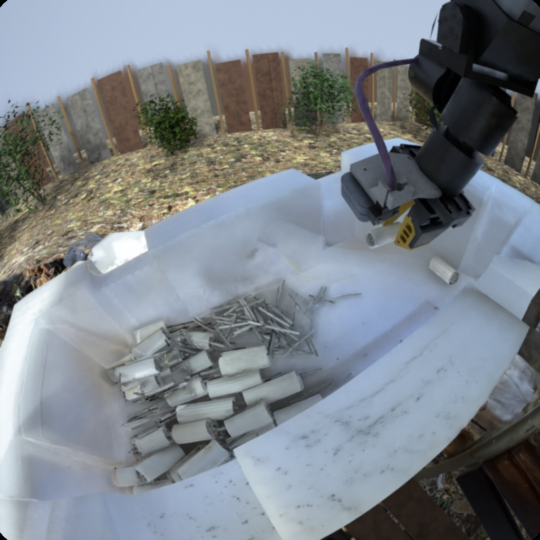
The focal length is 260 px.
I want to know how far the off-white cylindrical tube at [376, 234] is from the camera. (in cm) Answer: 27.4 cm
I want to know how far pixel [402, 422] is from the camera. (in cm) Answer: 10.0 cm
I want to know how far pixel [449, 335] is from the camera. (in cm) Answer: 12.6 cm
